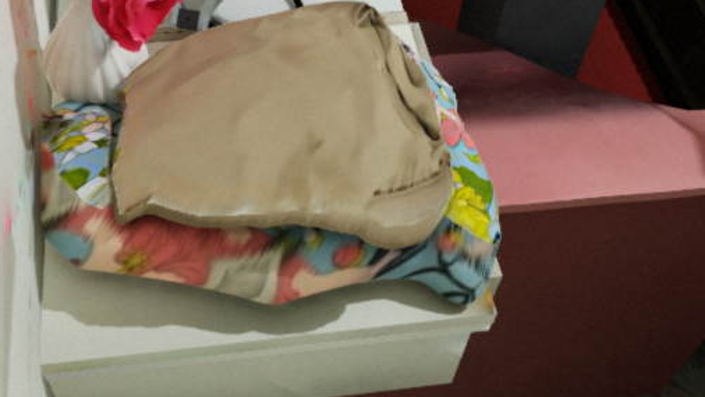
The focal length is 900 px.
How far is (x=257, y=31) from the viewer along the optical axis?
0.71 meters

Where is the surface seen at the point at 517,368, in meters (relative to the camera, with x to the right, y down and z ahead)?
(0.264, 0.272, 1.468)

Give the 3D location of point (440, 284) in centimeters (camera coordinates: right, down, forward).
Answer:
(6.4, 6.3, 66.1)

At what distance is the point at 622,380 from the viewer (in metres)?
1.59

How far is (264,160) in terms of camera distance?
62.4 cm

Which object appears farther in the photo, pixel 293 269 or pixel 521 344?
pixel 521 344

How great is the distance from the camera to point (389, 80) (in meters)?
0.68

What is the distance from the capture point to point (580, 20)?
1210 millimetres

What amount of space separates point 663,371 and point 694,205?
534 millimetres

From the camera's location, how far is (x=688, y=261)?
1266 mm

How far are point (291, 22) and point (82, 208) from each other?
0.22 metres

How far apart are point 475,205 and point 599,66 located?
35.29 inches

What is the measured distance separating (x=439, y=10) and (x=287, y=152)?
3.167ft

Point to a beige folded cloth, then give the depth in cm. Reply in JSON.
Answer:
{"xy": [300, 156], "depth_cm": 62.7}

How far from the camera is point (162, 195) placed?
613 millimetres

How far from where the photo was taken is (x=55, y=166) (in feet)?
2.12

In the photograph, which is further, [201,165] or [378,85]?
[378,85]

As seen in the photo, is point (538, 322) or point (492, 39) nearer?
point (492, 39)
